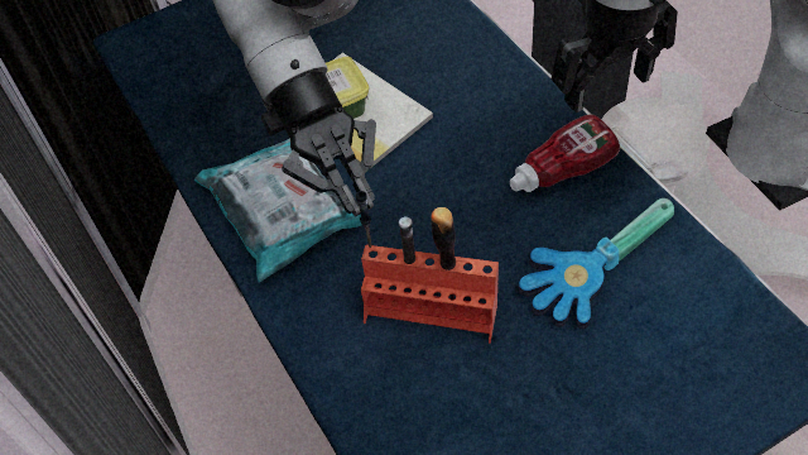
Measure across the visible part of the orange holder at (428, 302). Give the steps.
True size ≈ 17.8 cm
Edge pixels: (362, 285), (497, 303)
Size in pixels = sqrt((497 - 362)^2 + (303 - 285)^2) = 136 px
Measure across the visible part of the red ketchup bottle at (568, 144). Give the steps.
True size ≈ 8.1 cm
Edge pixels: (559, 129), (585, 174)
Size in pixels = sqrt((585 - 559)^2 + (174 - 129)^2) = 52 px
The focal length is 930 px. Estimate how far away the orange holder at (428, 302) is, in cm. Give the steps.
Depth = focal length * true size / size in pixels = 930 * 17.8 / 136 = 121.7 cm
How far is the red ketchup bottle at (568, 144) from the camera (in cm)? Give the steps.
Depth = focal length * true size / size in pixels = 930 * 8.1 / 52 = 144.9 cm
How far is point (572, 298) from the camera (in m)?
1.245
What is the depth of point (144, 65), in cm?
161.4
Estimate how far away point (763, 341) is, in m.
1.214
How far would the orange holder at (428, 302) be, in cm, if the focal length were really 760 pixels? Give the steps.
Depth = focal length * true size / size in pixels = 760 * 17.8 / 136 = 99.5 cm
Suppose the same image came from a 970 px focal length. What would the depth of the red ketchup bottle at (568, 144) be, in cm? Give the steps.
Depth = focal length * true size / size in pixels = 970 * 8.1 / 52 = 151.1 cm
